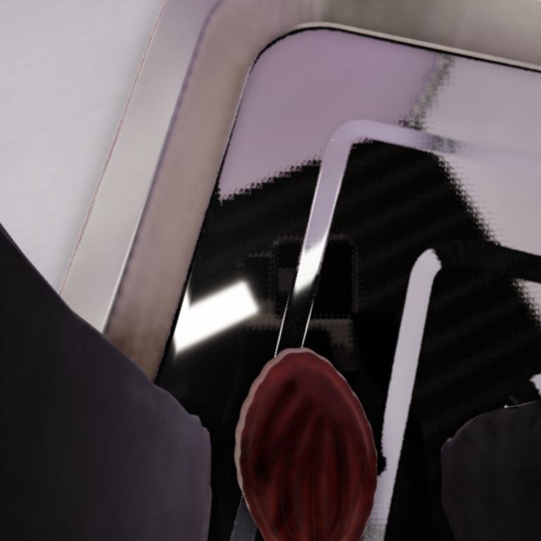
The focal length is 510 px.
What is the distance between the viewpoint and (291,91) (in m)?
0.113

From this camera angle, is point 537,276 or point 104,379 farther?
point 537,276

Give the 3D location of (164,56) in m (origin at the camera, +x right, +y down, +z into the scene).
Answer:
(-0.021, -0.043, 0.103)

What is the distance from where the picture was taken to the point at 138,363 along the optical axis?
9.5 centimetres

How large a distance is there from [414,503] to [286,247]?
0.054 m

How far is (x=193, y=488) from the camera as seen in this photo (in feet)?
0.211

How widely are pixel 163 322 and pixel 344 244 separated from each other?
40 millimetres

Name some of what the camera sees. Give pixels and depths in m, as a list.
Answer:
- reddish-brown oval chocolate [291, 457]: 0.079 m

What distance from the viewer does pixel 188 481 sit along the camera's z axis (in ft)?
0.200

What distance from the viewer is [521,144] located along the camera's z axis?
4.32 inches

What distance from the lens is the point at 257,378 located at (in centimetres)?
9.5

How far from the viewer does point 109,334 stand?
90mm

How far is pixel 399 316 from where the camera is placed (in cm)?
10.0

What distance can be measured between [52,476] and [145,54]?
0.096m

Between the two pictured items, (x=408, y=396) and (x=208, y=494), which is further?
(x=408, y=396)

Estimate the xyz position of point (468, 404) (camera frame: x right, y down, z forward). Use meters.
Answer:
(0.038, 0.026, 0.097)

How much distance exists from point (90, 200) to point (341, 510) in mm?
78

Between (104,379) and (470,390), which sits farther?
(470,390)
